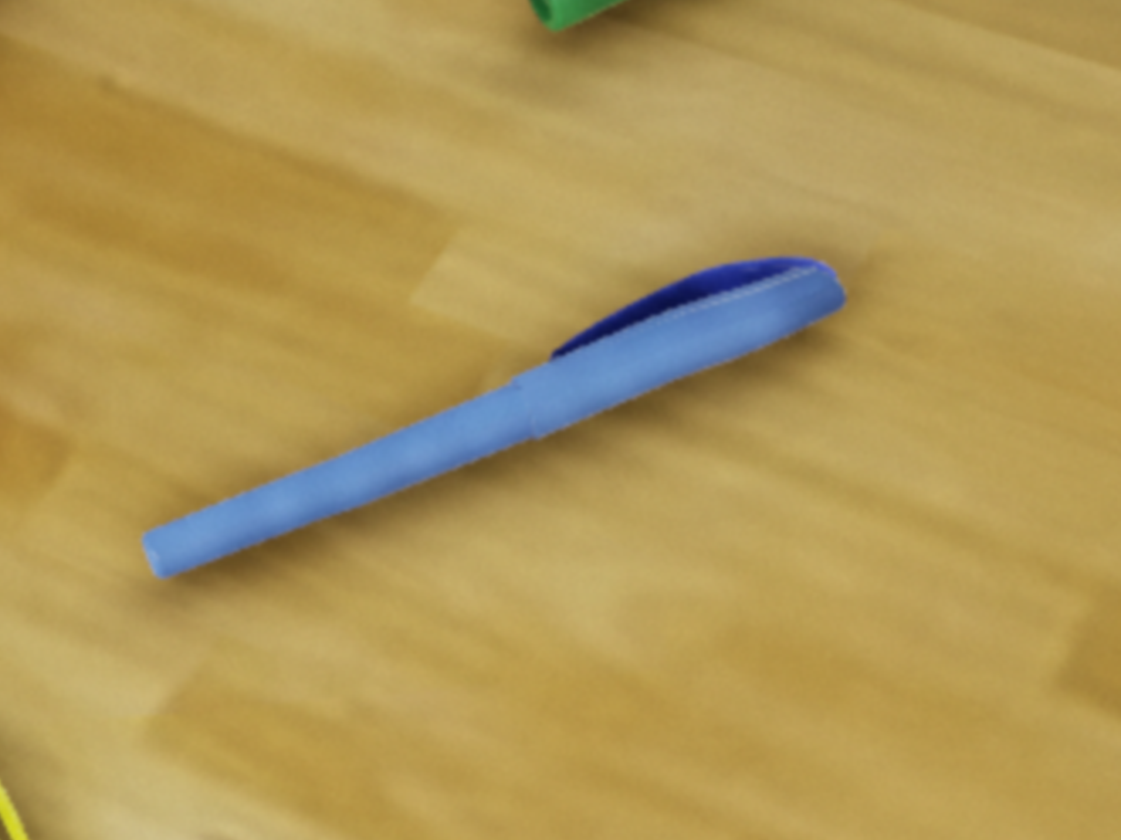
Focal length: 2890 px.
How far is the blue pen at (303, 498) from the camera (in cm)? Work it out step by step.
Physical size: about 7.5 cm
Endpoints: (149, 562), (527, 407)
Size in pixels = sqrt((527 - 149)^2 + (562 - 407)^2) = 409 px
Distance from the camera = focal length * physical size / size in pixels = 2890 * 7.5 / 409 = 53.0 cm
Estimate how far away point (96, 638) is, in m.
0.538
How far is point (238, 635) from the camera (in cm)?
53.2
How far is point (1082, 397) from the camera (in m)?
0.525
